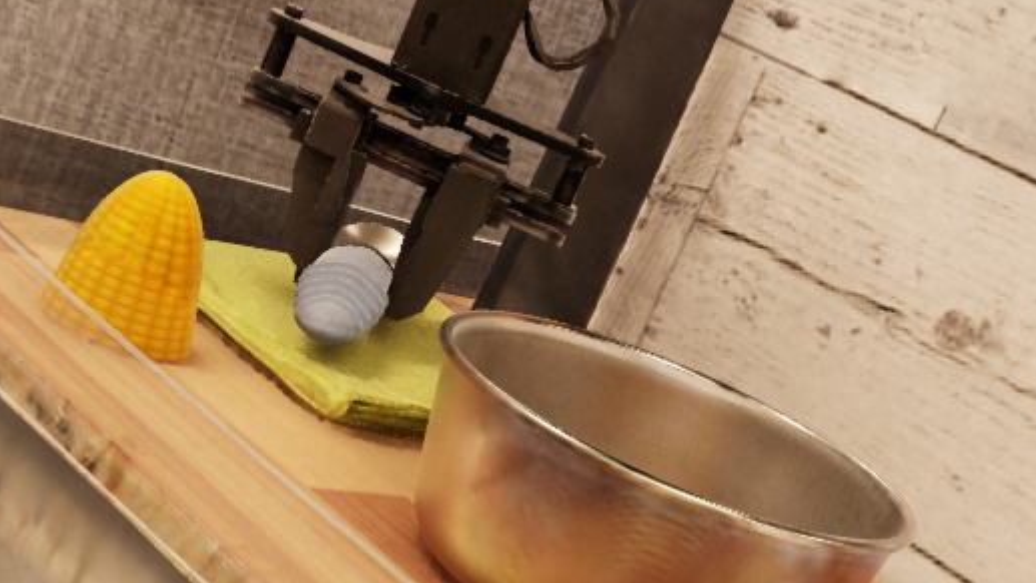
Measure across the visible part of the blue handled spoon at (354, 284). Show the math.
True span ≈ 2.3 cm
Opposite edges: (302, 273), (386, 292)
Apparent span = sqrt((386 - 302)^2 + (292 - 273)^2) = 86 px
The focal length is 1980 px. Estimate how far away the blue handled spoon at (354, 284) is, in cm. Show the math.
Depth = focal length * true span / apparent span = 1980 * 2.3 / 86 = 53.0 cm
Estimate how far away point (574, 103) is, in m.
0.619
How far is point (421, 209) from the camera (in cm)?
54.6
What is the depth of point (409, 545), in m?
0.442
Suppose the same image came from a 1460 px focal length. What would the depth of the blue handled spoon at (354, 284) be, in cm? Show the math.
Depth = focal length * true span / apparent span = 1460 * 2.3 / 86 = 39.0 cm
